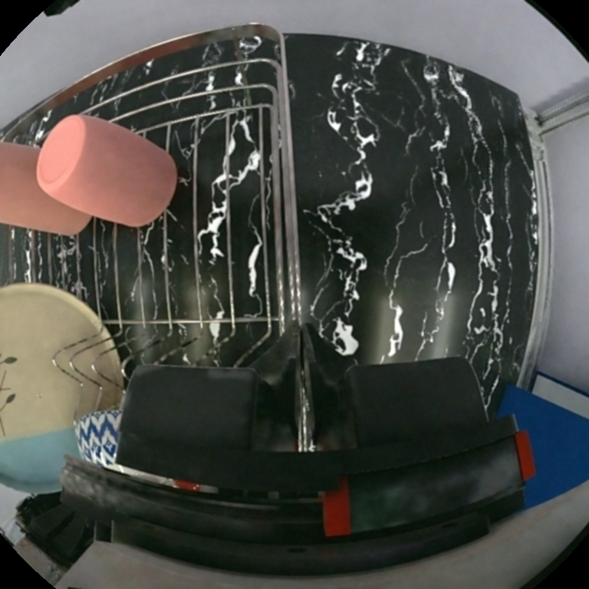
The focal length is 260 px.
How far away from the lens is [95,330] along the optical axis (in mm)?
218

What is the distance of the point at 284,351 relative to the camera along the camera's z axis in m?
0.10

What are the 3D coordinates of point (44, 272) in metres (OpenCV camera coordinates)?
(-0.346, -0.030, 0.242)

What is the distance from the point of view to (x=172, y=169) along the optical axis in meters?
0.19

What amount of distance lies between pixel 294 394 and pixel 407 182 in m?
0.23

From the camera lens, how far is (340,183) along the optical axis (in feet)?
0.74

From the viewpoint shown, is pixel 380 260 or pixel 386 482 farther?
pixel 380 260

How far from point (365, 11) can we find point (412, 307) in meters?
0.35

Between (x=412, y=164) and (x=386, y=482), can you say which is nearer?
(x=386, y=482)

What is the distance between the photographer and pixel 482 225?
228 mm

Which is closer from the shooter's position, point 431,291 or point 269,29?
point 269,29

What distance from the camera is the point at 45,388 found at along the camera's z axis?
0.15 meters

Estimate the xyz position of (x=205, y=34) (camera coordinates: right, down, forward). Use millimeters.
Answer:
(-59, -172, 104)

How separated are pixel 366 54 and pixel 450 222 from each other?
0.22 m

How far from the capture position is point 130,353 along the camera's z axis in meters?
0.25

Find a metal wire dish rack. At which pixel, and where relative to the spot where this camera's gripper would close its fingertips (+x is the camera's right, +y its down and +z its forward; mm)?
[248,27], offset (-33, -187, -39)

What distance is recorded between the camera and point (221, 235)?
0.770ft

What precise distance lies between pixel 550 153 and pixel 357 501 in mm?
563
